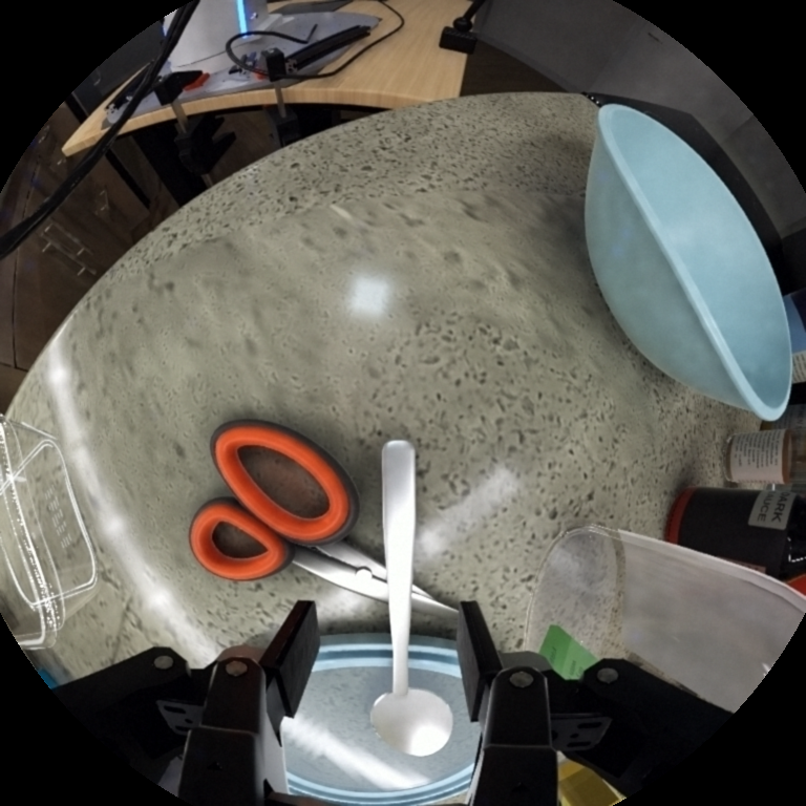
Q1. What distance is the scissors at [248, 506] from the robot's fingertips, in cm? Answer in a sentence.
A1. The distance separating the scissors at [248, 506] from the fingertips is 6.6 centimetres.

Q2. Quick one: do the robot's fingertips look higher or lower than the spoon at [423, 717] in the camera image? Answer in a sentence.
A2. In the camera image, the robot's fingertips appear higher than the spoon at [423, 717].

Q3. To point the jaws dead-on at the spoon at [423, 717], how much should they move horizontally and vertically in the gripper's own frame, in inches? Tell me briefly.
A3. Go 0.6 inches right and 3.5 inches down.

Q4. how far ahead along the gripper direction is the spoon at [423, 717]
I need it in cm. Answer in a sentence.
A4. Only counting the approach direction, the spoon at [423, 717] is forward of the fingertip plane by 2.3 centimetres.

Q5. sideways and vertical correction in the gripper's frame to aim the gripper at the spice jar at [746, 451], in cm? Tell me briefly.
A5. Go 26.1 centimetres right and 4.2 centimetres up.

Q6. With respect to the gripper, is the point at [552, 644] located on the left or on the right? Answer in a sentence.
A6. To line up with the point at [552, 644], the gripper must shift right.

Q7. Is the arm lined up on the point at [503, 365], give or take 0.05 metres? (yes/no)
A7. No.

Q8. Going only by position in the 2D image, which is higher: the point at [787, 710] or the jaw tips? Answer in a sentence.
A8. The jaw tips are higher in the 2D image.

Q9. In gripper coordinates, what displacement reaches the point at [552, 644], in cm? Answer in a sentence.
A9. It's 6.8 centimetres right, 2.6 centimetres down and 0.6 centimetres forward in the gripper's frame.

